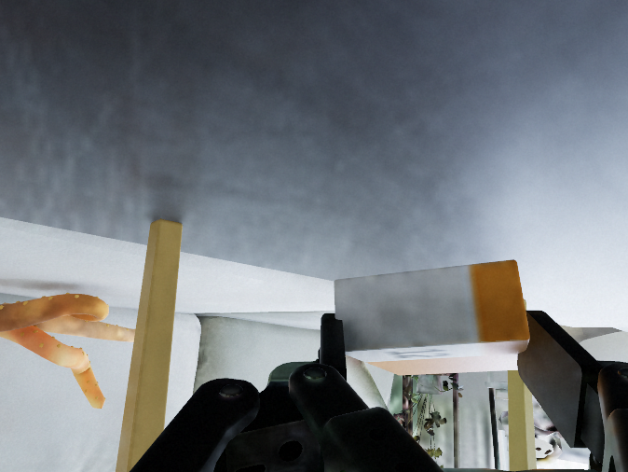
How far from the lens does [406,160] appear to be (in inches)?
9.40

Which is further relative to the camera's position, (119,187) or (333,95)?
(119,187)

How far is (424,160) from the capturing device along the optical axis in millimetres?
238

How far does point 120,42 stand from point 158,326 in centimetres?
23.9

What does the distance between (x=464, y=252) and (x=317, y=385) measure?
34.0 cm

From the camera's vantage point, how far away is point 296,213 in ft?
1.10

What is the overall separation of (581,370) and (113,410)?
1.15m

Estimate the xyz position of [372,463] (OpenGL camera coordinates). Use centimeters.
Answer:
(0.9, -3.5, -7.9)

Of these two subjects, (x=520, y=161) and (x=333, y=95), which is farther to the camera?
(x=520, y=161)

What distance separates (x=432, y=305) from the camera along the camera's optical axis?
0.467 ft

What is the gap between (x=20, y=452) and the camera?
97.0cm

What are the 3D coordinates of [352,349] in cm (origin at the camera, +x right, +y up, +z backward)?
(1.1, -3.2, -14.6)

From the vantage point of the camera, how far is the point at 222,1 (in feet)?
0.45

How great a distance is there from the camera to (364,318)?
0.15 meters

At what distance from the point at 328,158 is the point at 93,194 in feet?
0.55

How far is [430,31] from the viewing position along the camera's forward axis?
0.14 m

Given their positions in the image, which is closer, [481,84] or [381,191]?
[481,84]

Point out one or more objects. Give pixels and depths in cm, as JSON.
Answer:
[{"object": "orange carton", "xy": [418, 332], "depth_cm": 14.1}]
